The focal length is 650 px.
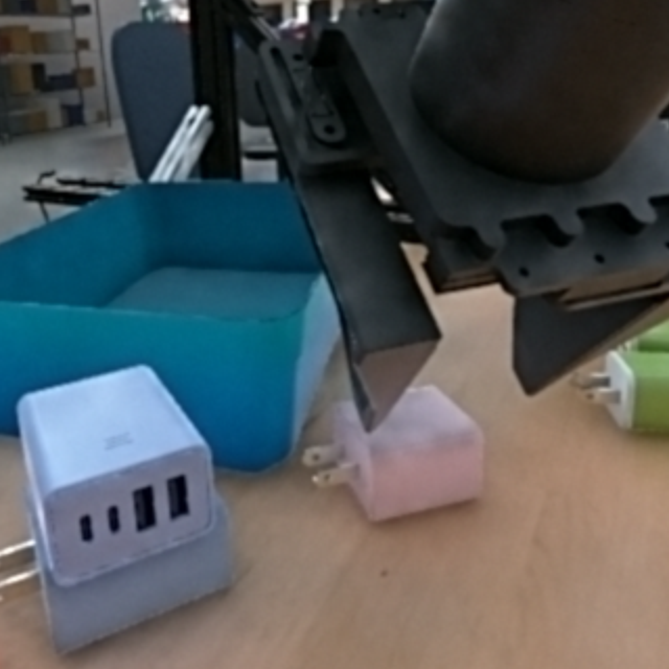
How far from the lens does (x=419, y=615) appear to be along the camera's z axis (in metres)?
0.210

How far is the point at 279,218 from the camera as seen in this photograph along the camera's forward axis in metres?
0.467

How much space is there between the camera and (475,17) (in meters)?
0.131

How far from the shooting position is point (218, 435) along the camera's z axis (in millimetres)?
255

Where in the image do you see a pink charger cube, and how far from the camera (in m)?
[400,463], 0.235 m

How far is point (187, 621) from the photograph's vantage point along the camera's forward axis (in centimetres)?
20.3

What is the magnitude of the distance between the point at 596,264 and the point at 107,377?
14.8 cm

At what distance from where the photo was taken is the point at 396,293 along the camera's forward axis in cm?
16.3

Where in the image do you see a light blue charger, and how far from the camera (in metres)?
(84, 477), 0.165 metres

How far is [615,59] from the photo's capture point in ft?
0.406

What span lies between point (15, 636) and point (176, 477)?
0.233 feet

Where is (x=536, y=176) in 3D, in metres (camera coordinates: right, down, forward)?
(0.046, -0.038, 0.155)

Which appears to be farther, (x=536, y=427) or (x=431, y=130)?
(x=536, y=427)

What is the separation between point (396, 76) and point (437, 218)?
1.78 inches

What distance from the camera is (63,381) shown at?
0.258 m

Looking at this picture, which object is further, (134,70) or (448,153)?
(134,70)

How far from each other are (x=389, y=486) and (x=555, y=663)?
2.52 inches

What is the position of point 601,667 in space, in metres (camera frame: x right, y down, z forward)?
(0.066, 0.083, 0.199)

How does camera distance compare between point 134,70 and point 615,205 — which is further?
point 134,70
